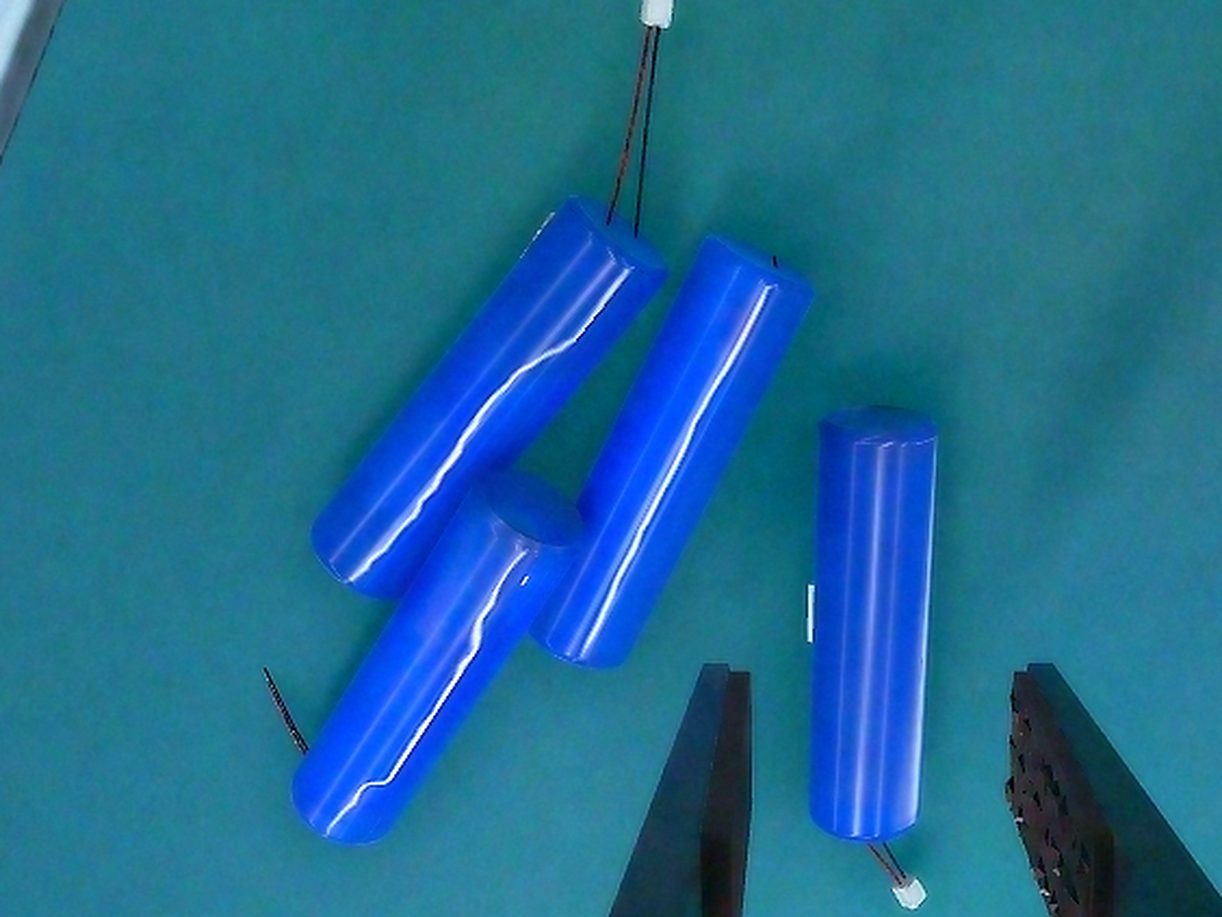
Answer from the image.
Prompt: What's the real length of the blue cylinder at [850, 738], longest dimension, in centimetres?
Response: Approximately 6.8 cm

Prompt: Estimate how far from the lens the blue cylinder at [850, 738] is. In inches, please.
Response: Approximately 8.7 in

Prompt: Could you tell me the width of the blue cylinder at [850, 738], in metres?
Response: Approximately 0.018 m

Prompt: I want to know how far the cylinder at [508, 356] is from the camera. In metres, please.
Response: Approximately 0.203 m

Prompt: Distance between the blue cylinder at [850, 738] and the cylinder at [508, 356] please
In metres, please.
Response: Approximately 0.077 m

